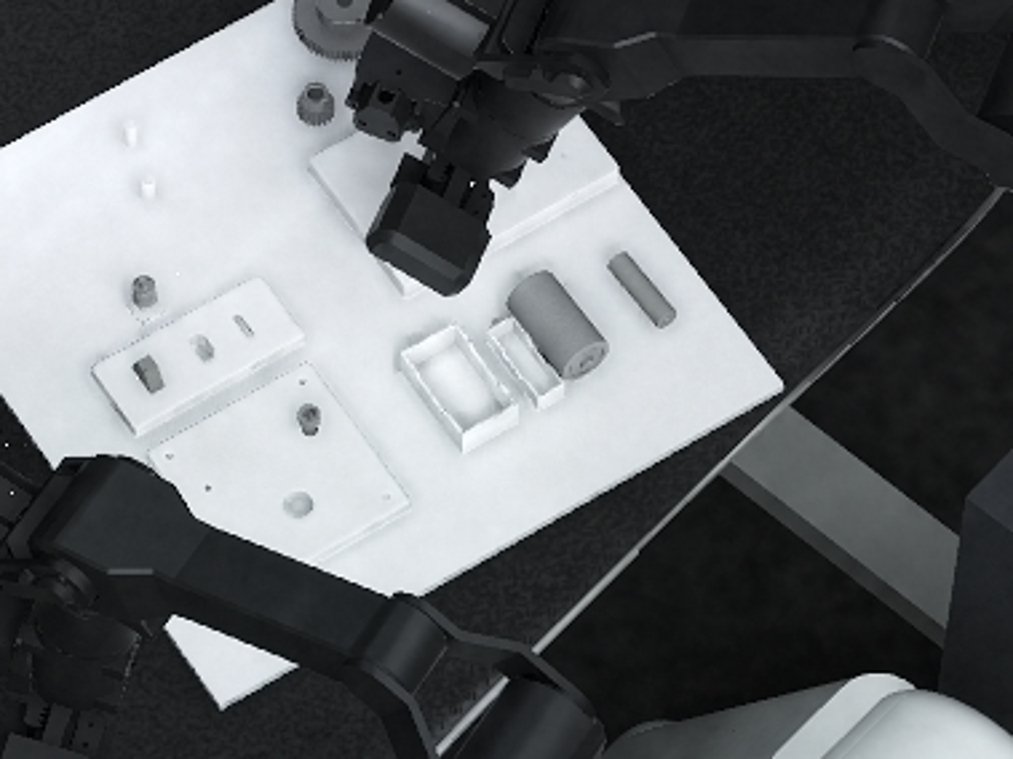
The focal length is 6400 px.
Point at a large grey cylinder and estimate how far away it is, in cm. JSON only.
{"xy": [549, 303], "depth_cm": 368.9}
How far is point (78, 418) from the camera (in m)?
3.705
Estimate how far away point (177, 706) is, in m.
3.610
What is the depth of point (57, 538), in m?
3.237
